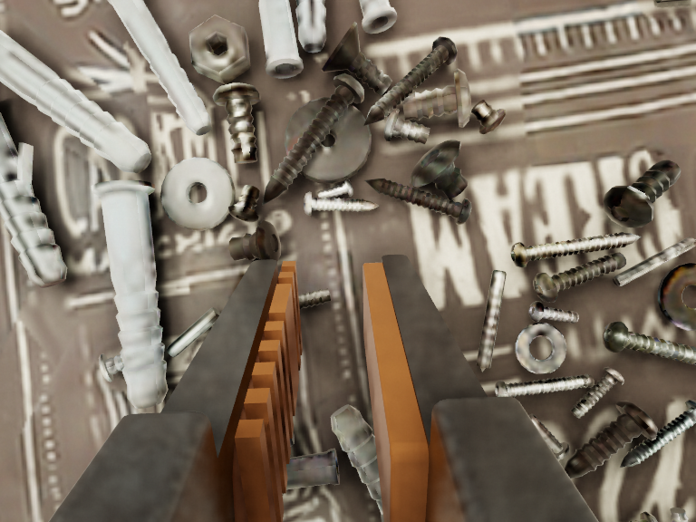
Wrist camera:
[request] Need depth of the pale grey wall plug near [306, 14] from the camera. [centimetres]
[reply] Around 8.2 centimetres.
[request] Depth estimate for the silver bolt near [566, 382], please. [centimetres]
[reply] Around 8.1 centimetres.
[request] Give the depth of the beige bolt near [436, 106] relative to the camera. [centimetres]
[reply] Around 8.1 centimetres.
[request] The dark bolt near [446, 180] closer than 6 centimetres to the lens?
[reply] No.
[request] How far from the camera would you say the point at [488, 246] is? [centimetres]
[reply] Around 8.6 centimetres.
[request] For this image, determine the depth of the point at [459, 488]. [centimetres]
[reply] Around 2.6 centimetres.
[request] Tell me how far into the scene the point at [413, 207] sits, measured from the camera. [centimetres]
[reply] Around 8.6 centimetres.
